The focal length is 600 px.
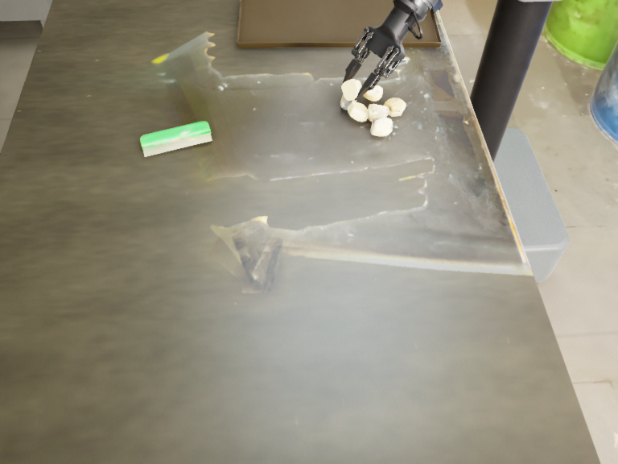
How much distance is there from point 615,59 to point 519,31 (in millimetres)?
1179

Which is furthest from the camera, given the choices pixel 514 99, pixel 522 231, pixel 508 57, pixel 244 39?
pixel 522 231

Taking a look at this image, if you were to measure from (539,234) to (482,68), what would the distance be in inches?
23.33

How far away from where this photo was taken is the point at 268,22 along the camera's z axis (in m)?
1.392

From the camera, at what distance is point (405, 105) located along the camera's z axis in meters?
1.205

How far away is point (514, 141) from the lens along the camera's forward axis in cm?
218.1

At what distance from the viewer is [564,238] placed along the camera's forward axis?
1914 mm

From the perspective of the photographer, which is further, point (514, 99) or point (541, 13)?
point (514, 99)

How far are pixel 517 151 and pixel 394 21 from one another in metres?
1.198

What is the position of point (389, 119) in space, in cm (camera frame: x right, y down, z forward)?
(15.3, -21.5, 115.1)

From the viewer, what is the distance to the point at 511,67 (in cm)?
158.9

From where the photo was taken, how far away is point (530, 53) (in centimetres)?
157.1

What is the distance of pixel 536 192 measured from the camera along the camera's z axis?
2.030 meters

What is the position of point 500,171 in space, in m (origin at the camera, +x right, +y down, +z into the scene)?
(0.663, -0.211, 2.089)

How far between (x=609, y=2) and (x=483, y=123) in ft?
4.279

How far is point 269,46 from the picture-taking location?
4.378 ft

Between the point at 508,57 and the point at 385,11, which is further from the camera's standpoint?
the point at 508,57
